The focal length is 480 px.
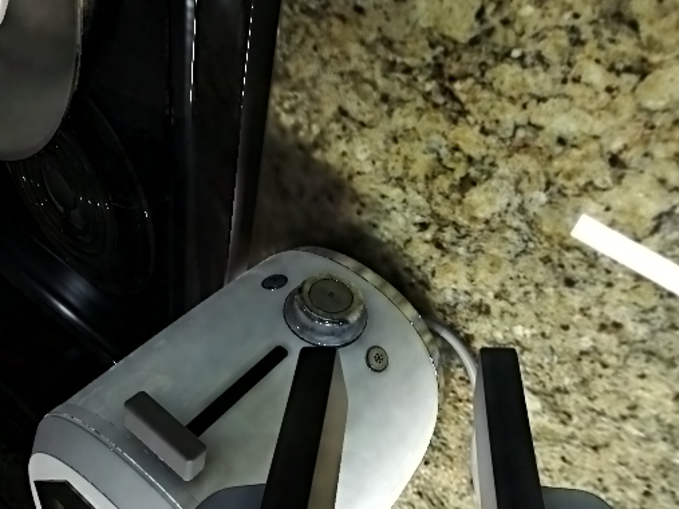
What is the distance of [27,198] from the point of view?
46.6cm

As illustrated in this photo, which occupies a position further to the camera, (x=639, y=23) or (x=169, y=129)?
(x=169, y=129)

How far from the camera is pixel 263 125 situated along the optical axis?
0.346 m

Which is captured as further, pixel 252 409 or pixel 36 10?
pixel 36 10

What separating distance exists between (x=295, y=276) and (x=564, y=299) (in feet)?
0.535

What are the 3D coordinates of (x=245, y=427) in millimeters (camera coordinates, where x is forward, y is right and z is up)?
(235, -39, -80)

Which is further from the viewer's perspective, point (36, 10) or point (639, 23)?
point (36, 10)

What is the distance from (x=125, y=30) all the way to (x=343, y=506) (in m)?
0.298

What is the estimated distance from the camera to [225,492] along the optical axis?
80mm

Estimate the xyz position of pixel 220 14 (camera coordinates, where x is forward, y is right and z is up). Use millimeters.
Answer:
(272, -60, 131)

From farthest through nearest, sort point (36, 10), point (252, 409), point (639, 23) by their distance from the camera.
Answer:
point (36, 10), point (252, 409), point (639, 23)

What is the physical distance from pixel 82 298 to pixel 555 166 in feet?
1.532

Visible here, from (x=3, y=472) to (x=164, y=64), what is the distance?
36.6 cm

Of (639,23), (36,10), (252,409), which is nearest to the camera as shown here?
(639,23)

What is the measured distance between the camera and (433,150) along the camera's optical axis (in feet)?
0.889

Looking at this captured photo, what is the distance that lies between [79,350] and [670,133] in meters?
0.534

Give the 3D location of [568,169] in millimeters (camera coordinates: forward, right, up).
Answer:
(226, 119, 44)

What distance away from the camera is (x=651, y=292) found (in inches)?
8.84

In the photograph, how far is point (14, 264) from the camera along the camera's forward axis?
573 mm

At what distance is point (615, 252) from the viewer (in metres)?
0.228

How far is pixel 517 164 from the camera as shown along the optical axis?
242 mm

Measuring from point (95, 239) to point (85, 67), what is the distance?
202 millimetres

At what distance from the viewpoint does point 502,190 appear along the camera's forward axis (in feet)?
0.833
